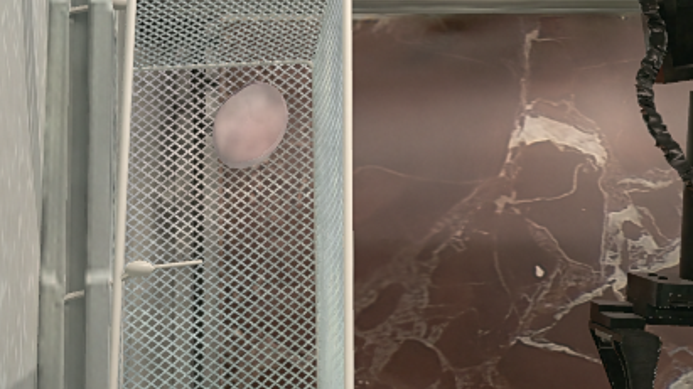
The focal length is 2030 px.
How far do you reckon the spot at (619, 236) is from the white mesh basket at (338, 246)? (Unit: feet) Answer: ~1.3 ft
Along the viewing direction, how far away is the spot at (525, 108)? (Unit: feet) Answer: 4.3 ft, roughly.
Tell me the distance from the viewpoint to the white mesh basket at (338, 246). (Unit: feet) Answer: Roughly 3.1 ft.
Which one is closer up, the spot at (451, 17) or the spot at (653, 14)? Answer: Closer: the spot at (653, 14)
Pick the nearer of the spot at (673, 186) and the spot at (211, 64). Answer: Looks like the spot at (211, 64).
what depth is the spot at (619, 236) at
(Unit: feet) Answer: Somewhere near 4.2 ft.
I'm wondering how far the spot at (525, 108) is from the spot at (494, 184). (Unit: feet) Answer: Estimated: 0.2 ft.
